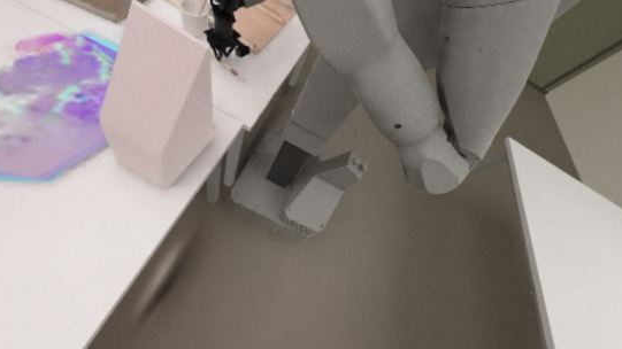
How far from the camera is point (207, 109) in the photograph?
0.555m

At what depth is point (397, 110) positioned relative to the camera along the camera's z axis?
33.7cm

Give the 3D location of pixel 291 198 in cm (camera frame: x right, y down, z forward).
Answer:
(-9.7, 11.5, 110.1)

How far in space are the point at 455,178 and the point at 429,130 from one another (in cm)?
12.0

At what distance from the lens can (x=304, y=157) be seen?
955 mm

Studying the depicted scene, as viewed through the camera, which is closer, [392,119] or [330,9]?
[330,9]

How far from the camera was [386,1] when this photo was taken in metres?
0.278

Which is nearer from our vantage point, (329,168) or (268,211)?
(329,168)

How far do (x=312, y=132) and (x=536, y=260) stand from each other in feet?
3.808

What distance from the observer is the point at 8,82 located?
0.532 m

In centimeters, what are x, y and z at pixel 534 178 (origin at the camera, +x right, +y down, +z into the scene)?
(129.8, 2.3, 134.0)

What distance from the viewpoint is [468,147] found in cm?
38.6

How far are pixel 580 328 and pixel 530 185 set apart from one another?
2.220 feet

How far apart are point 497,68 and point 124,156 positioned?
2.385 feet

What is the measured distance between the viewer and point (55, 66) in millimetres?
592

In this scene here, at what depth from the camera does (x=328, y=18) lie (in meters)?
0.265

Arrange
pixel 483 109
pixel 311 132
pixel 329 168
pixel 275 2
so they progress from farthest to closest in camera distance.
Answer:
pixel 275 2, pixel 329 168, pixel 311 132, pixel 483 109
